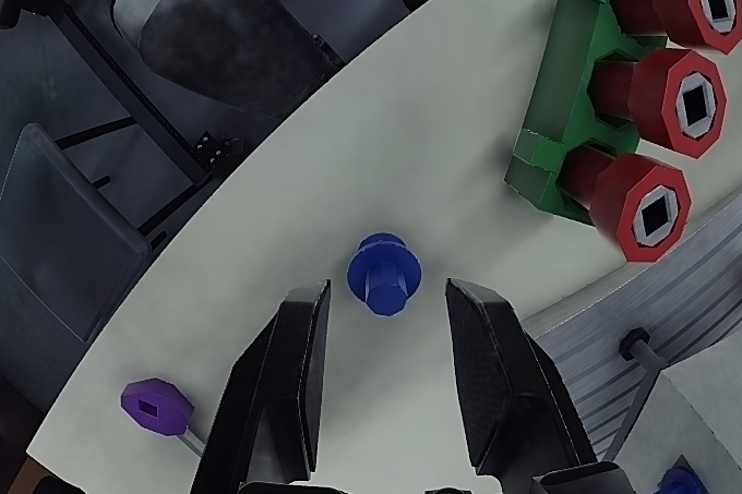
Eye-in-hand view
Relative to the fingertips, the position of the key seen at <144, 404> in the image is lower.
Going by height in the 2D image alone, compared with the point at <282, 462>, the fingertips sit higher.
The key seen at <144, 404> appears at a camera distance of 6 inches.
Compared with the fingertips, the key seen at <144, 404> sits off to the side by 5 inches left.
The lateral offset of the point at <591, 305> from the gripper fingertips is 3 inches right.
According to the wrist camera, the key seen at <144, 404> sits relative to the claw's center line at 4 inches down.
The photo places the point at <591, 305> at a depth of 5 inches.
